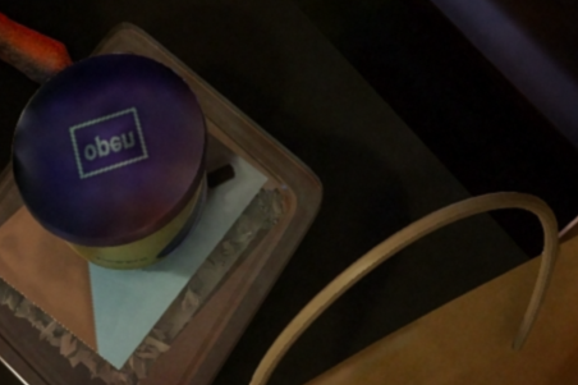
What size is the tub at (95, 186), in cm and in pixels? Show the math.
Actual span ~ 9.4 cm
Edges: (19, 195), (200, 104)
Span in the image = sqrt((200 - 19)**2 + (195 - 104)**2) = 203 px
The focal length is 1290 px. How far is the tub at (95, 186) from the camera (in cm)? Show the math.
Depth = focal length * actual span / span in the image = 1290 * 9.4 / 203 = 59.7 cm
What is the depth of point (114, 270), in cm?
64.2
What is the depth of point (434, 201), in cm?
72.0
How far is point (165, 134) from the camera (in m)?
0.604
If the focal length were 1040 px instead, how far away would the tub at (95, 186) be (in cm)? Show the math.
Depth = focal length * actual span / span in the image = 1040 * 9.4 / 203 = 48.2 cm
